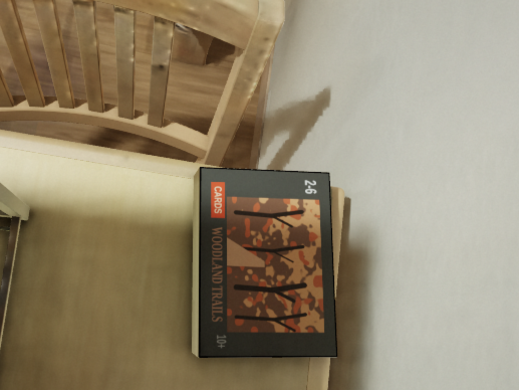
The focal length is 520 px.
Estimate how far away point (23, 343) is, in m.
0.54
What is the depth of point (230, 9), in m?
0.54
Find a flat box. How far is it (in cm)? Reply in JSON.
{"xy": [267, 213], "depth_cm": 54.6}
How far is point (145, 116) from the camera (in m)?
0.82
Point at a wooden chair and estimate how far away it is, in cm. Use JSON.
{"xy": [254, 18], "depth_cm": 53.6}
